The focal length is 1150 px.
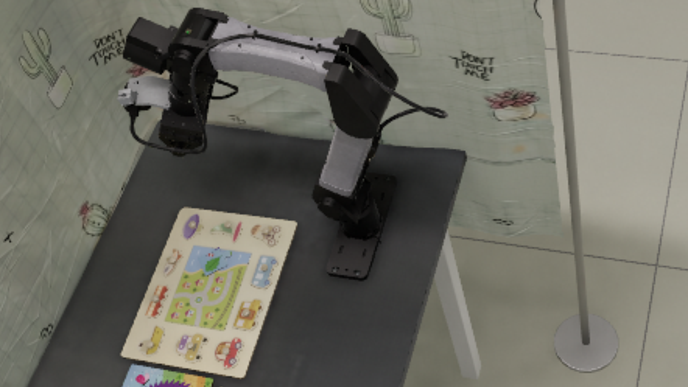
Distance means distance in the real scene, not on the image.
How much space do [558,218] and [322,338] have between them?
1.719 feet

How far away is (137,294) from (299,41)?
0.599 metres

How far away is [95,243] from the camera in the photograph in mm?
1981

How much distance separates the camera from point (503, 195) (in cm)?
200.5

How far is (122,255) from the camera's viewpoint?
6.421 feet

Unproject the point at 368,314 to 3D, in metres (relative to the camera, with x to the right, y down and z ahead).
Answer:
(0.038, 0.189, 1.795)

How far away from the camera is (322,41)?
1524 millimetres

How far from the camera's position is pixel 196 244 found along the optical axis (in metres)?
1.929

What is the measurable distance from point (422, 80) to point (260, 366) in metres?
0.513

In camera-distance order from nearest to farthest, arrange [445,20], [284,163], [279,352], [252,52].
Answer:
[252,52], [445,20], [279,352], [284,163]

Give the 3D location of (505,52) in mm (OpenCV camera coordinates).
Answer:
(239, -210, 1689)

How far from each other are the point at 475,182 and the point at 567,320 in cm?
65.2

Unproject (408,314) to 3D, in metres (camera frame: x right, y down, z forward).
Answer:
(0.100, 0.188, 1.780)

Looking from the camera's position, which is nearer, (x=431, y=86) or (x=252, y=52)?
(x=252, y=52)

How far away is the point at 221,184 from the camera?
1999mm

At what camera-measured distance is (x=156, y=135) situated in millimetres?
2093

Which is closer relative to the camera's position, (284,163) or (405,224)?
(405,224)

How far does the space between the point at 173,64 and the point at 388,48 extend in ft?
1.161

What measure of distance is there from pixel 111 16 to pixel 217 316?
51.5 cm

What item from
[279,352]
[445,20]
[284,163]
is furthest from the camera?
[284,163]

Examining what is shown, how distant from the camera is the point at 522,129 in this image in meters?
1.846

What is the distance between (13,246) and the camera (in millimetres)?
1768

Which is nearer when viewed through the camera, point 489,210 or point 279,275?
point 279,275
